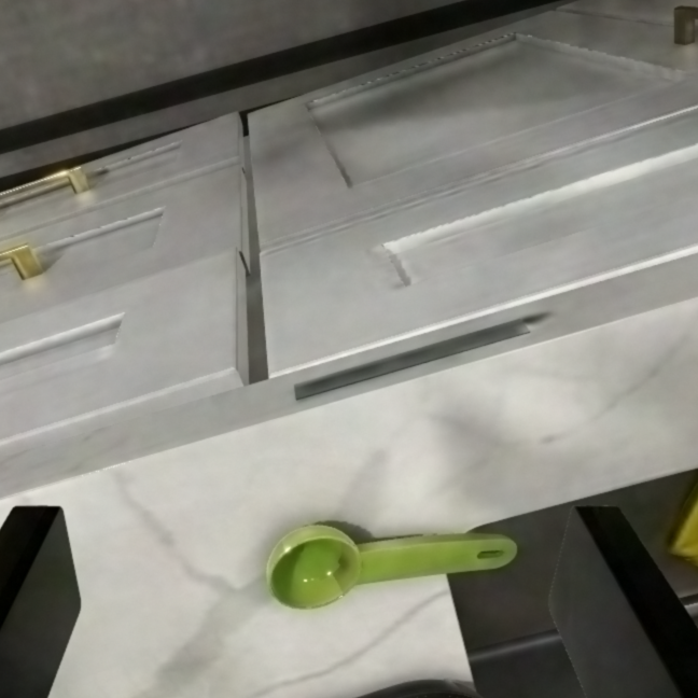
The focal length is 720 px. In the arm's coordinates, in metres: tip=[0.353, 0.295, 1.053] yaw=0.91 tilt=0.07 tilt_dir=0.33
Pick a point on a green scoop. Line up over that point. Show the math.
Green scoop: at (326, 563)
Where the gripper would land: (247, 40)
Gap right in the picture ~ 0.022 m
Gap up in the picture ~ -0.147 m
Picture right, in the arm's axes = (cos(yaw), sin(yaw)) = (cos(0.91), sin(0.91)) = (0.614, 0.790)
Picture up, in the arm's axes = (-sin(yaw), cos(yaw)) = (-0.790, 0.614)
Move = gap right * picture right + gap up * picture up = 0.022 * (0.614, 0.790) + (-0.147) * (-0.790, 0.614) = (0.130, -0.073) m
Goal = tip + move = (0.353, 0.295) + (0.130, -0.073) = (0.483, 0.222) m
Length of the move = sqrt(0.130**2 + (-0.073)**2) = 0.149 m
Lined up before the move (within 0.02 m)? 0.149 >= 0.02, so no
